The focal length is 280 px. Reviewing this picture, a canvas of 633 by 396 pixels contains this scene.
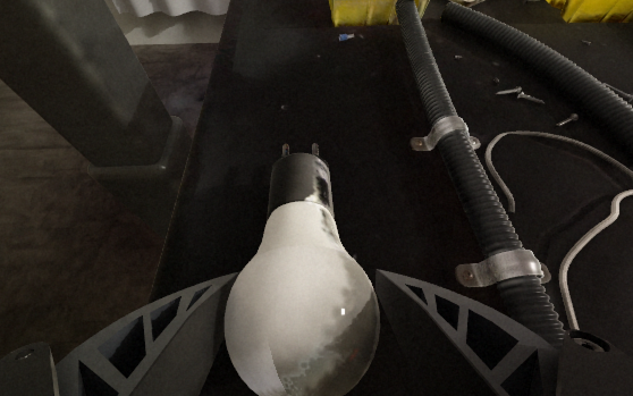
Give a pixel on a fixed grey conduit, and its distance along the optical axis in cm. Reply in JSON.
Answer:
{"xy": [494, 220], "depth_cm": 15.8}

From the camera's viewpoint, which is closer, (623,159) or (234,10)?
(623,159)

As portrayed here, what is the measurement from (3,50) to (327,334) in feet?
1.24

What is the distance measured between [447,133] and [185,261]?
192 millimetres

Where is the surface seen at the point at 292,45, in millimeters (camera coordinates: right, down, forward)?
(-25, -156, 285)

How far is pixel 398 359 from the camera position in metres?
0.14

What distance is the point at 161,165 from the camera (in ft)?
1.30

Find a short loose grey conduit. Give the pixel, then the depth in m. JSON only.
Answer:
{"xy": [629, 131], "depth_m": 0.205}

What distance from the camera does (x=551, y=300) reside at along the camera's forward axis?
0.507ft

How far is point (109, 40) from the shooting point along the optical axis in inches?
11.89

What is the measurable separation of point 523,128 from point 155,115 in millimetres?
434

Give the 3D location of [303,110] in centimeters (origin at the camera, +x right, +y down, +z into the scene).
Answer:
(-1.1, -7.3, 23.3)

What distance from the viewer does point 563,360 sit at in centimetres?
5.3

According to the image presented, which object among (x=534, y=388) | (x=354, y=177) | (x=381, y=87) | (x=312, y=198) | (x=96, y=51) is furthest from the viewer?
(x=96, y=51)

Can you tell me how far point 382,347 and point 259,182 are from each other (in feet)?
0.41

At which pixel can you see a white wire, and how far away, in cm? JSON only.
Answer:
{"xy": [589, 237], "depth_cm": 16.1}

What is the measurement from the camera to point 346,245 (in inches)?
6.67

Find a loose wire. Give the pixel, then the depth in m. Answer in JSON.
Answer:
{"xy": [600, 153], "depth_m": 0.204}

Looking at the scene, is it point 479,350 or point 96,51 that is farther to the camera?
point 96,51

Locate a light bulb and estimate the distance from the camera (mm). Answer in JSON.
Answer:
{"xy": [276, 311], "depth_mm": 82}

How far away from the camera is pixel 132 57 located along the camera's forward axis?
0.34m

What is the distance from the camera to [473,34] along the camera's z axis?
28.8 centimetres
